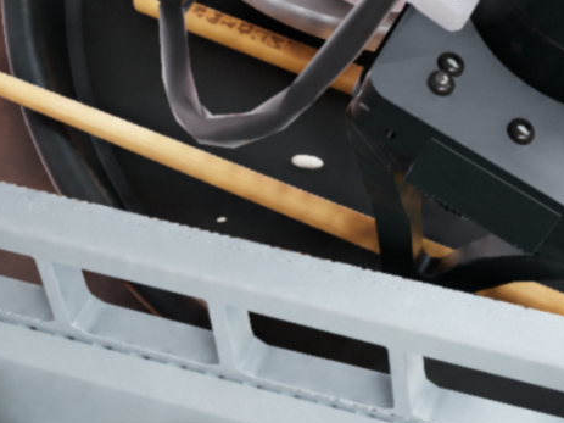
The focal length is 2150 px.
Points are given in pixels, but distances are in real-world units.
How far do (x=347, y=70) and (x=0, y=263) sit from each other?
106 millimetres

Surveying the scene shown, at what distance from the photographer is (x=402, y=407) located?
453mm

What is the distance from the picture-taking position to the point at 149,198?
0.569m

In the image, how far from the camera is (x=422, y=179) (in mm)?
439

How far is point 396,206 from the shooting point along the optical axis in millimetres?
493

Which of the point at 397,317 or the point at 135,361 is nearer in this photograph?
the point at 397,317

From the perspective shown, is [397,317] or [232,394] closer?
[397,317]

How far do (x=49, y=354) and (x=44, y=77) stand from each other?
11.3 centimetres

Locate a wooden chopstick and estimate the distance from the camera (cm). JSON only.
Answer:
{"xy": [31, 98], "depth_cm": 55.9}

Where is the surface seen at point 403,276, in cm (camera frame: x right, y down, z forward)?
(3.0, 1.6, 52.2)

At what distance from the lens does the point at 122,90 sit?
59.1 cm

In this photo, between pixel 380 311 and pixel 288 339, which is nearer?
pixel 380 311

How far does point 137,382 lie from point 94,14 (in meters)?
0.162

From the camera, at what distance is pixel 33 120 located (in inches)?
22.12

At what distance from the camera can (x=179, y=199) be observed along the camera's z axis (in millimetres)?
568

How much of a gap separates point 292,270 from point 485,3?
6.7 centimetres

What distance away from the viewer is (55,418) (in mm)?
501

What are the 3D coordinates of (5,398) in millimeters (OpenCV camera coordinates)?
(-64, 43, 502)
